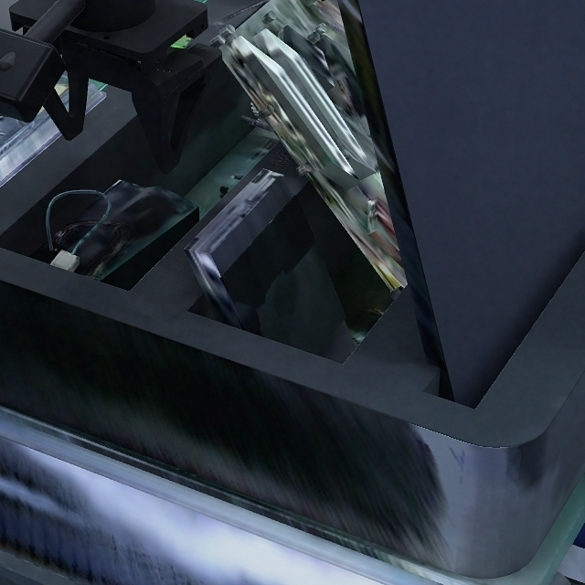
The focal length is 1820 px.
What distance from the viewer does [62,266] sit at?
43.14 inches

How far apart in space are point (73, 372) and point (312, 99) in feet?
0.76

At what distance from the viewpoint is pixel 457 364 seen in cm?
101.1

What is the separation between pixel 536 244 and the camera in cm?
108.4

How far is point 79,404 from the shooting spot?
1.10 metres

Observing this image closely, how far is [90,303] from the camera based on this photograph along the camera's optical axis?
1.05 meters

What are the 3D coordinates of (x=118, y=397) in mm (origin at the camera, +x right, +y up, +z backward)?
(-103, -62, -1075)

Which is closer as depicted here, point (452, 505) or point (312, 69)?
point (452, 505)

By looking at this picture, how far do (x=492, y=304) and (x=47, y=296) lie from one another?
25.7cm

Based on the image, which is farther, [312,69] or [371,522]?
[312,69]

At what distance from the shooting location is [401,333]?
1028 mm

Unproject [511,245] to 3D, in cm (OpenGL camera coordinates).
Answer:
(12.7, 2.7, -105.6)

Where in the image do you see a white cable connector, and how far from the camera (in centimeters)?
(70, 260), 109.9 centimeters

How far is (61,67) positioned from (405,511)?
0.31m

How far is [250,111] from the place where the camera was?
1.37 m

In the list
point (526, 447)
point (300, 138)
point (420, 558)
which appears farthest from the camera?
point (300, 138)

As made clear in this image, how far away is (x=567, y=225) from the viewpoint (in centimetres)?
111.9

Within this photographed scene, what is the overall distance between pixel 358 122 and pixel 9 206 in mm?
237
